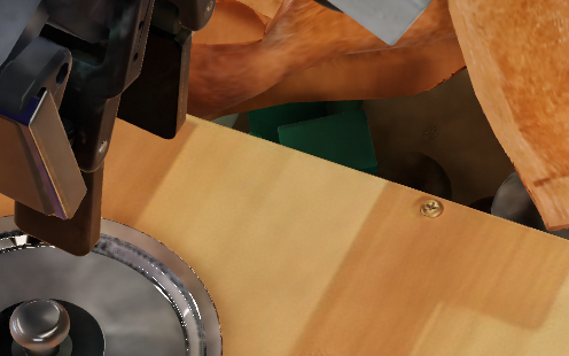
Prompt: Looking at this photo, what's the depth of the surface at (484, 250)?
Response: About 97.1cm.

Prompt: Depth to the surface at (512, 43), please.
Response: About 101.6cm.

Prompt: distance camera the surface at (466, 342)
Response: About 94.9cm.

